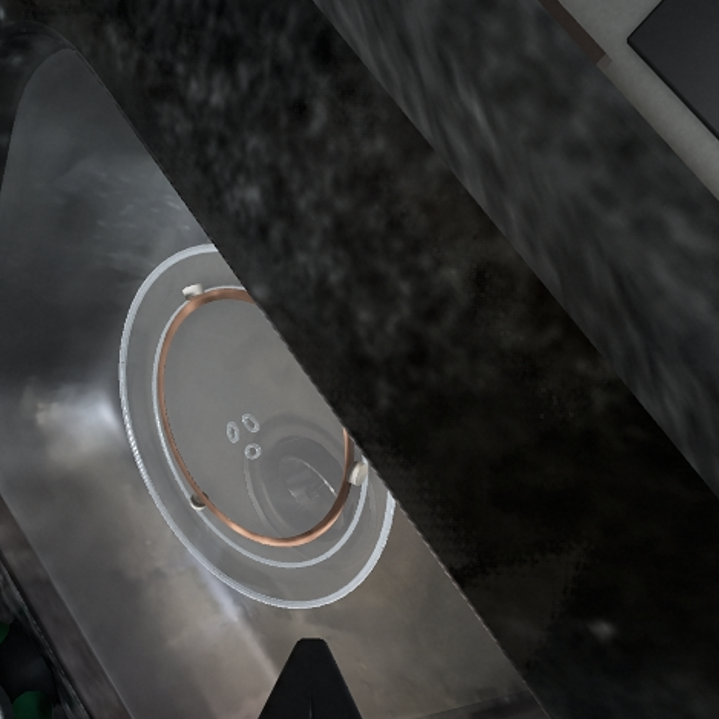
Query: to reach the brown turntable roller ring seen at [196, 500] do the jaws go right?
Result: no
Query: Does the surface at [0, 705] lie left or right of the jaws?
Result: left
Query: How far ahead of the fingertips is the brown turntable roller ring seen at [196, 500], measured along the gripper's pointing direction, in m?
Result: 0.266 m
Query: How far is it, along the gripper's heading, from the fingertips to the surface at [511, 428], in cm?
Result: 2.6 cm
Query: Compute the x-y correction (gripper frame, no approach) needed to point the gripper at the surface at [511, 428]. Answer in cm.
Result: right by 4.6 cm, up by 4.0 cm
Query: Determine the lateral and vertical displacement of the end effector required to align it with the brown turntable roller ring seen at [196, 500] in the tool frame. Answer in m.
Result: left by 0.092 m, down by 0.105 m
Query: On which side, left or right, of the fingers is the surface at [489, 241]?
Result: right
